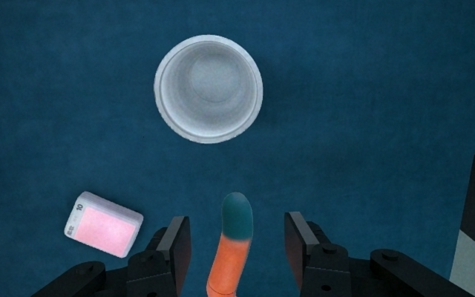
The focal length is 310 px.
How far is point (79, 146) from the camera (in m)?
0.343
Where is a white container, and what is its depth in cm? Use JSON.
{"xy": [222, 75], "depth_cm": 31.1}
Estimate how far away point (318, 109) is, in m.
0.336
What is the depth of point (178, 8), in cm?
30.1
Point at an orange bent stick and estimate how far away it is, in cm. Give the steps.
Pixel: (226, 265)
Edge pixels: (223, 293), (242, 193)
Apparent size = sqrt((242 - 223)^2 + (293 - 193)^2) = 102 px
Real size ≈ 6.2 cm
Depth = focal length * real size / apparent size = 310 * 6.2 / 102 = 18.8 cm
